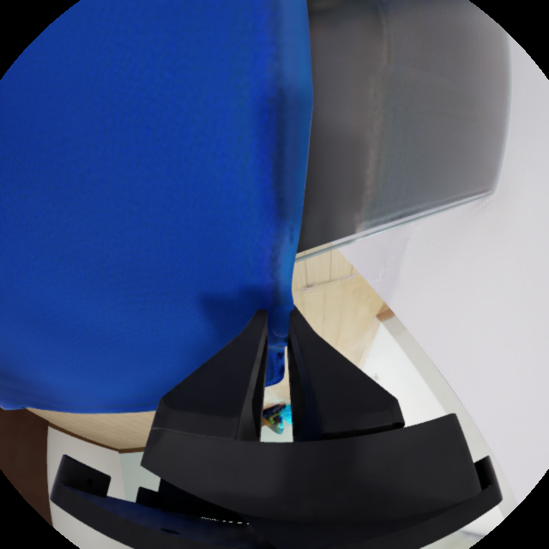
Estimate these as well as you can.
> the depth at the spot at (276, 370)?
A) 15.2 centimetres
B) 7.4 centimetres
A)
> please estimate depth for the spot at (214, 358)
A) 3.1 centimetres
B) 2.2 centimetres
C) 4.3 centimetres
D) 6.1 centimetres
D)
> The spot at (65, 236) is how far from the camera?
A) 6.4 centimetres
B) 3.5 centimetres
A)
> Please compute the straight-line distance between the spot at (276, 370) and the spot at (214, 358).
A) 5.2 centimetres
B) 10.2 centimetres
B)
